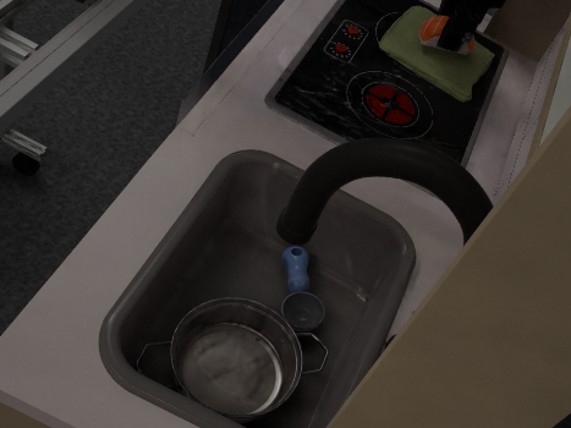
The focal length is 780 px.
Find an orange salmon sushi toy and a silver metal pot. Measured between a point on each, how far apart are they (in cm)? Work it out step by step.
Orange salmon sushi toy: pixel (433, 33), depth ≈ 81.2 cm
Silver metal pot: pixel (224, 363), depth ≈ 60.9 cm
Offset in the image plane ≈ 35.1 cm
Depth offset = 81.2 - 60.9 = 20.3 cm
Distance = √(offset in the image plane² + depth offset²) = √(35.1² + 20.3²) = 40.5 cm
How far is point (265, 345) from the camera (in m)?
0.632
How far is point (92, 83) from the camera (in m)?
1.493
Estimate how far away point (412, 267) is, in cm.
65.0
